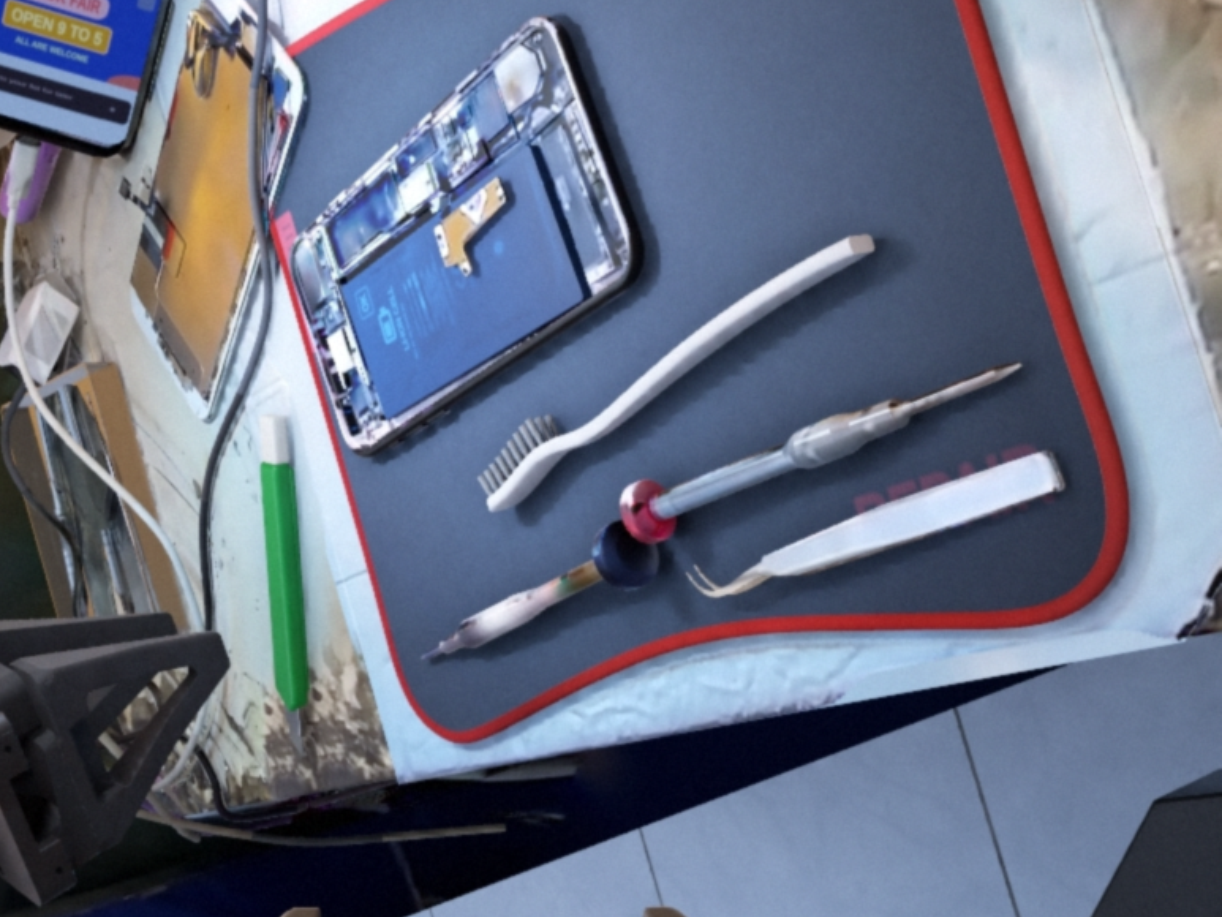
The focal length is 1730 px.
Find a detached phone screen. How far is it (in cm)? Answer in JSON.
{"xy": [181, 293], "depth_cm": 65.5}
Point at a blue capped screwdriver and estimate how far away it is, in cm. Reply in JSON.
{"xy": [615, 566], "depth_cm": 46.1}
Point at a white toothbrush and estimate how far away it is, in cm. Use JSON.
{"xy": [678, 366], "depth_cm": 43.8}
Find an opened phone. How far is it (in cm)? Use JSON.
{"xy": [555, 230], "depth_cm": 47.1}
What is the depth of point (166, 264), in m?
0.657
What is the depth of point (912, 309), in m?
0.387
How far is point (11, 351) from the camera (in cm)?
74.1
